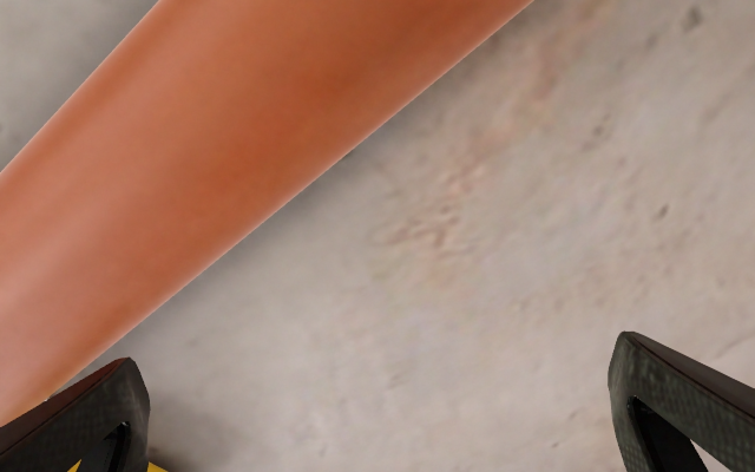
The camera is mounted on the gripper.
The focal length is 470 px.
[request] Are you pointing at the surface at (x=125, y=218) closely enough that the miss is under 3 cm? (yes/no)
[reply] No.
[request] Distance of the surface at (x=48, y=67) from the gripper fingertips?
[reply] 14.0 cm.
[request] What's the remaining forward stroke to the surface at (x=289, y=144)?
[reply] 3.4 cm.
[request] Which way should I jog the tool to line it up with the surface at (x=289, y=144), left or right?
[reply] Left.
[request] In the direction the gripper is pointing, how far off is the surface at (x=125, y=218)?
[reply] 3.0 cm.
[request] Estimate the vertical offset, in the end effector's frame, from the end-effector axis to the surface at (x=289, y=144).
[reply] Up: 3.6 cm.
